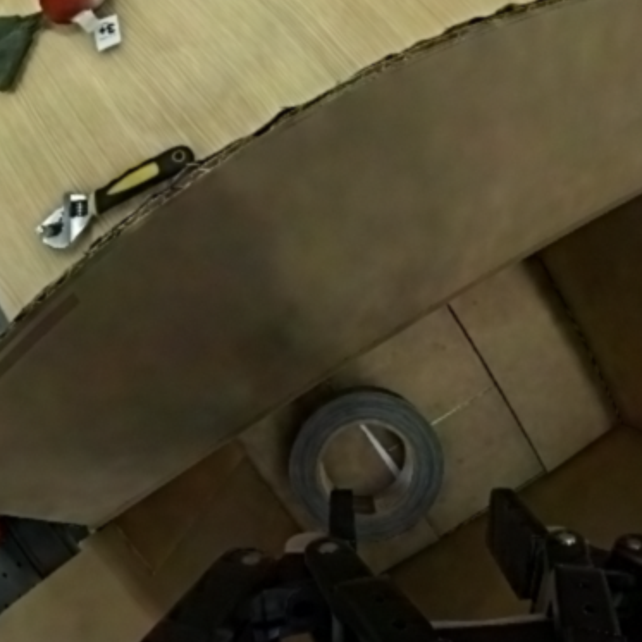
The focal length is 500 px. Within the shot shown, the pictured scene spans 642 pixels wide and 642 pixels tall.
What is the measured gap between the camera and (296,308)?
140 mm

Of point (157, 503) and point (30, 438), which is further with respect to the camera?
point (157, 503)

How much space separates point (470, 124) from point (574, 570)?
10.6 cm

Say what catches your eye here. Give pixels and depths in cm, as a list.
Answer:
- adjustable wrench (76, 205): 44.5 cm
- plush radish (69, 0): 41.3 cm
- tape roll (408, 506): 38.4 cm

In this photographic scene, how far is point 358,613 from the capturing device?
0.253 feet

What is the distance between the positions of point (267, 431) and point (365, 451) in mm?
90

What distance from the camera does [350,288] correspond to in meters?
0.144

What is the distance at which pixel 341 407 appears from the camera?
0.389 meters

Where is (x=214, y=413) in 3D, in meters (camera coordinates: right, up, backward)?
(-0.035, -0.030, -0.161)

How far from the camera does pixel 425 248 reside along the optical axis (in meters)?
0.146

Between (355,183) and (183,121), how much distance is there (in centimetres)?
40.4

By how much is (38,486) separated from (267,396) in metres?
0.084

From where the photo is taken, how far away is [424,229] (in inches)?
5.47

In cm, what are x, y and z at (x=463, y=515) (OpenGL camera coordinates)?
(13.6, -17.9, -43.2)

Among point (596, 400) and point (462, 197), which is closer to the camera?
point (462, 197)

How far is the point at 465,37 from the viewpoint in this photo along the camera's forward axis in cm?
9.5

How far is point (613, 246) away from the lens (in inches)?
12.04
